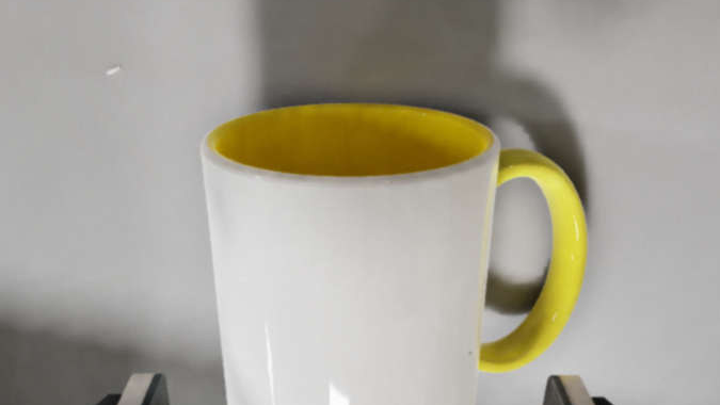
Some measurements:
Q: How far forward is the white cylinder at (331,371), measured from the fingertips along where the gripper points?
A: 7 mm
Q: Compute the distance along the gripper's forward axis from the finger tips to the point at (346,109).
A: 86 mm
Q: what correction lines the end effector up with the point at (346,109)? horizontal and vertical
A: left: 2 mm / up: 42 mm
